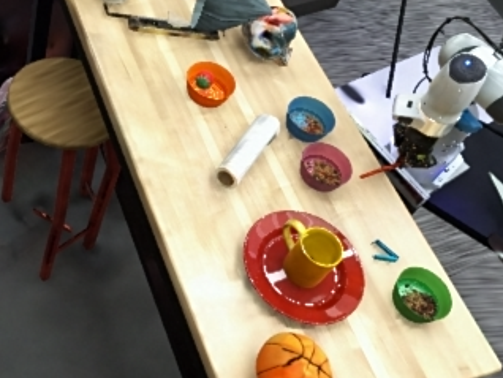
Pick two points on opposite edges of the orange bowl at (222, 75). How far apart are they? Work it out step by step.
Physical span ≈ 11.5 cm
Endpoints: (187, 84), (235, 84)
Span in pixels = 235 − 187 = 48 px
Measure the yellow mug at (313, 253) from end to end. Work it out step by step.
Physical span ≈ 11.9 cm
Endpoints: (313, 228), (313, 287)
Span in pixels = 287 − 228 = 59 px
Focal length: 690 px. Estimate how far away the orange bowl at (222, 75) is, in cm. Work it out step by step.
Distance from the camera = focal length × physical span / span in pixels = 690 × 11.5 / 48 = 165.3 cm
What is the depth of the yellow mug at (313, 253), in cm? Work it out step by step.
Distance from the camera = focal length × physical span / span in pixels = 690 × 11.9 / 59 = 139.2 cm
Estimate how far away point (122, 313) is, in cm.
232.3
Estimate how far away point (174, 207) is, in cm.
142.4
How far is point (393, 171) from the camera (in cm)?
181.5
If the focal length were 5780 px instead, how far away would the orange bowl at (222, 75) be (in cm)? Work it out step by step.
Distance from the camera = focal length × physical span / span in pixels = 5780 × 11.5 / 48 = 1384.8 cm
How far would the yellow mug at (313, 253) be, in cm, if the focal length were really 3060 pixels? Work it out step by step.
Distance from the camera = focal length × physical span / span in pixels = 3060 × 11.9 / 59 = 617.2 cm
